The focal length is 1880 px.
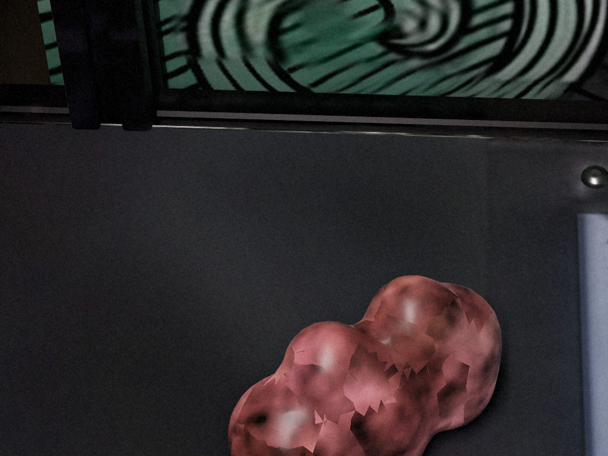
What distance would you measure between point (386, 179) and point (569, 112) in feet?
0.240

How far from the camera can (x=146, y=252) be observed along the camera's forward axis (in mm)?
616

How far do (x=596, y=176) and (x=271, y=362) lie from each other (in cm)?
13.3

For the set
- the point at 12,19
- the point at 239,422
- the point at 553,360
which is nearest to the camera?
the point at 239,422

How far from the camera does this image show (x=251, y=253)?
0.615 m

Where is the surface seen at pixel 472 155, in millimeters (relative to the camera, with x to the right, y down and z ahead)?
(58, -25, 642)

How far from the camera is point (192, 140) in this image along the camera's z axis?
2.134ft

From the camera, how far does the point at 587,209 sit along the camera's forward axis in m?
0.623

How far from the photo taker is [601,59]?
25.83 inches

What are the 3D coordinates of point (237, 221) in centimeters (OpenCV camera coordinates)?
(-2.2, -0.2, 62.4)

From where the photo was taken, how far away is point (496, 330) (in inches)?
21.58

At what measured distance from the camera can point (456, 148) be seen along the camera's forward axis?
644mm

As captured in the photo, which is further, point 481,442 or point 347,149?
point 347,149

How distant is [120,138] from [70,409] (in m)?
0.117

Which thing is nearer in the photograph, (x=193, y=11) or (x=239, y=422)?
(x=239, y=422)

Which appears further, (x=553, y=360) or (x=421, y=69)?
(x=421, y=69)

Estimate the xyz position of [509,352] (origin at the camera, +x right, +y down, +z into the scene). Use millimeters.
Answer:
(64, 39, 584)

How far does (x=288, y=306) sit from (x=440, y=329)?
0.263 ft

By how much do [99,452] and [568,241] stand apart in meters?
0.168

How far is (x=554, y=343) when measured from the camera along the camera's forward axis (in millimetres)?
586

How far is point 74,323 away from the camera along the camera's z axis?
23.50 inches

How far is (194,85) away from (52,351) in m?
0.140

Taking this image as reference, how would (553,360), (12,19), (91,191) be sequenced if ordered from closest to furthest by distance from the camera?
(553,360), (91,191), (12,19)
